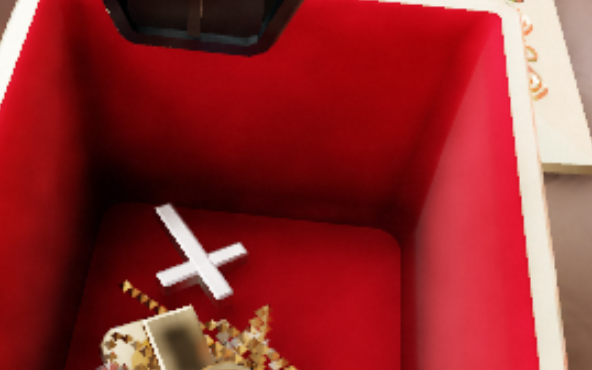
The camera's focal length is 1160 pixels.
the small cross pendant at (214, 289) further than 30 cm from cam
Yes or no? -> No.
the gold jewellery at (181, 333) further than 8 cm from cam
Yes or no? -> Yes.
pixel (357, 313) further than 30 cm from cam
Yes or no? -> No.
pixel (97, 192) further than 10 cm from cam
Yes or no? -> Yes.
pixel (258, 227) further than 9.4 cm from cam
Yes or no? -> Yes.
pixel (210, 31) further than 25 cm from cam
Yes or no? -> No.
